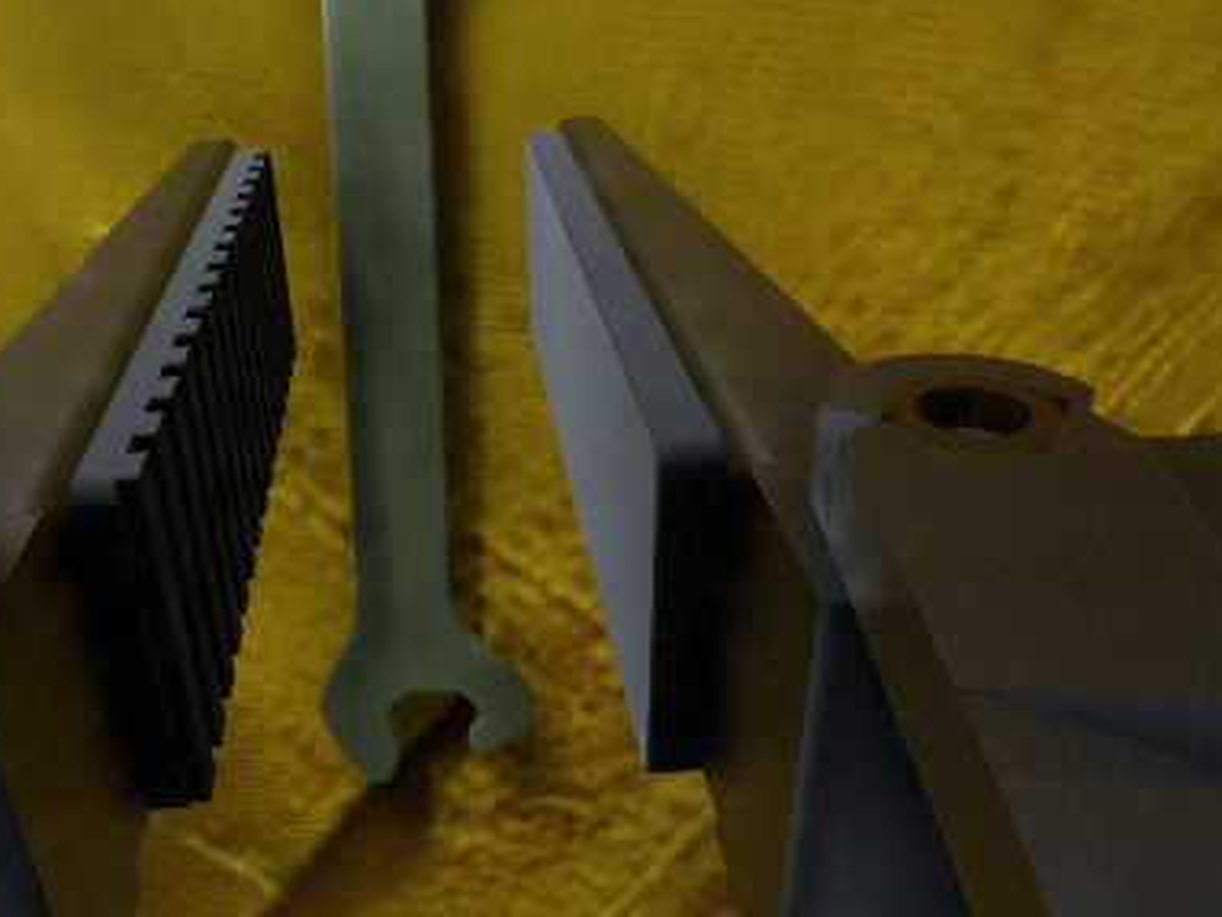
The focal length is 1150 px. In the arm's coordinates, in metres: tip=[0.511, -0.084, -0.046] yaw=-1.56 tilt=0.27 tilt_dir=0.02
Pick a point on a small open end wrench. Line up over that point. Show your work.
Small open end wrench: at (410, 548)
Where the gripper would land: (409, 239)
Gap right in the picture: about -0.002 m
Gap up in the picture: about -0.037 m
Picture right, in the arm's axes = (cos(yaw), sin(yaw)) = (cos(-1.56), sin(-1.56)) = (0.011, -1.000)
Picture up, in the arm's axes = (-sin(yaw), cos(yaw)) = (1.000, 0.011)
Move = gap right * picture right + gap up * picture up = -0.002 * (0.011, -1.000) + (-0.037) * (1.000, 0.011) = (-0.037, 0.002) m
Target = tip + move = (0.511, -0.084) + (-0.037, 0.002) = (0.474, -0.082) m
Length of the move = sqrt((-0.037)^2 + 0.002^2) = 0.037 m
Lined up before the move (within 0.02 m)? 0.037 >= 0.02, so no
